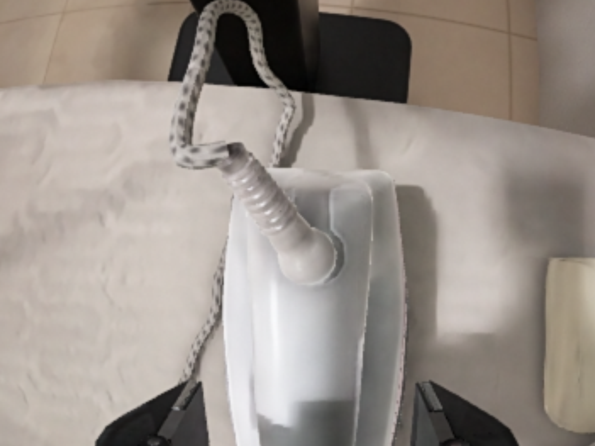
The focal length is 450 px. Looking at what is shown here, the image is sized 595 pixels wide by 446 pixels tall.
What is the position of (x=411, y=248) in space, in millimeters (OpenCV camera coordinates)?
(64, 14, 249)

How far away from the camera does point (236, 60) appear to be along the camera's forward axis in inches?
28.86

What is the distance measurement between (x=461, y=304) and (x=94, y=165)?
9.42 inches

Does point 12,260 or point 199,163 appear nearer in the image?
point 199,163

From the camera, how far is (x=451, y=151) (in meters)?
0.252

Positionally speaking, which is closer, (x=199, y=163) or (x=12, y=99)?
(x=199, y=163)

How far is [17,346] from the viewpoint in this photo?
257mm

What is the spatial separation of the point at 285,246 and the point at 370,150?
0.143 meters

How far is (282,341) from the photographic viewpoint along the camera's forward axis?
13.9cm

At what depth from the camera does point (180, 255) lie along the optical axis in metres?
0.257

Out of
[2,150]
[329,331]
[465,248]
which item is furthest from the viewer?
[2,150]

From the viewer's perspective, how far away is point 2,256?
26.3 cm

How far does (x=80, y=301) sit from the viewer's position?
259 mm

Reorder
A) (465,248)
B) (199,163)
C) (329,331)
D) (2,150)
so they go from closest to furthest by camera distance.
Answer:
(199,163) → (329,331) → (465,248) → (2,150)

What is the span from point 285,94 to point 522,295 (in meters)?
0.177

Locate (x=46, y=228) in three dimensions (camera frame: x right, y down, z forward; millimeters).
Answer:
(-164, 0, 265)

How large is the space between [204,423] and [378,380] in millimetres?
80

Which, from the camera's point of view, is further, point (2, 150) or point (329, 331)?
point (2, 150)

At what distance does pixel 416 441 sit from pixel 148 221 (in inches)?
7.62

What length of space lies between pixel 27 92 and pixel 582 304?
393 millimetres

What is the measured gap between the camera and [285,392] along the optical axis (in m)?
0.137

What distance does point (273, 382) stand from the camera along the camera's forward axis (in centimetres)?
13.8

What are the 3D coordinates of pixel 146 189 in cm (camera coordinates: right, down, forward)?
(-9.1, -2.1, 26.3)
